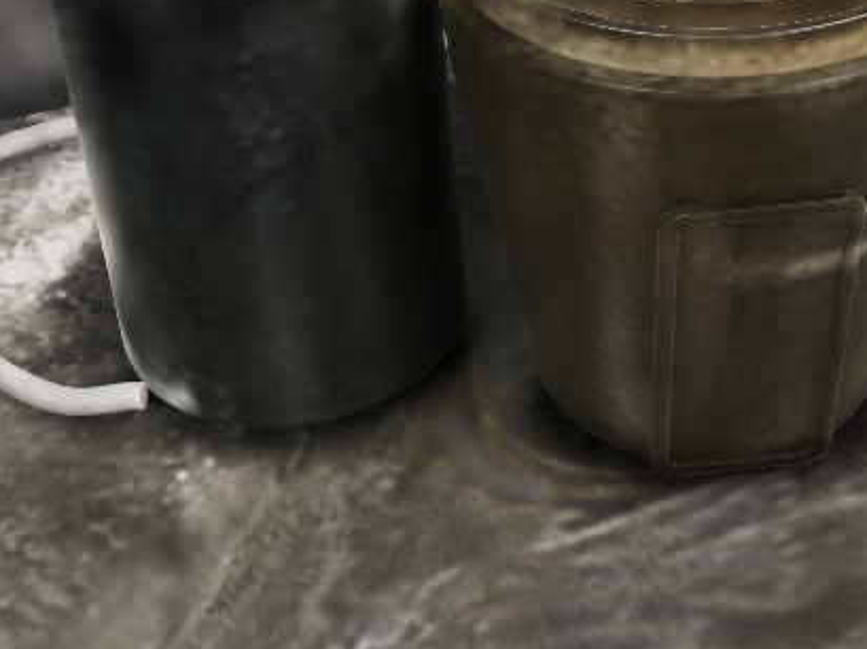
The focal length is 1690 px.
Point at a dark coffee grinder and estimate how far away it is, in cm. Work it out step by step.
Position in the image: (329, 191)
Edges: (85, 165), (451, 115)
Size in pixels = √((451 - 85)² + (165 - 115)²) = 369 px
Physical size ≈ 8.1 cm
Distance from the camera = focal length · physical size / size in pixels = 1690 · 8.1 / 369 = 37.1 cm
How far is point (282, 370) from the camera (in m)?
0.381
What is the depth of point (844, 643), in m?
0.335
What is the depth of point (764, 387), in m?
0.354
